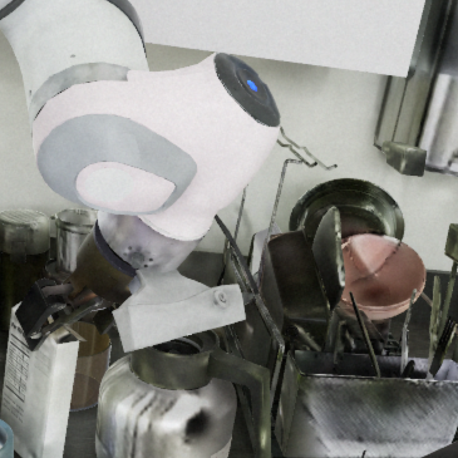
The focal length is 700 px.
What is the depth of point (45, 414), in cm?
76.0
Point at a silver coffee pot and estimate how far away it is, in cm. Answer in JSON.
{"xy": [173, 400], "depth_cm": 75.0}
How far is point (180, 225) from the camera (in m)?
0.56
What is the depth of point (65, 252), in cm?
100.2
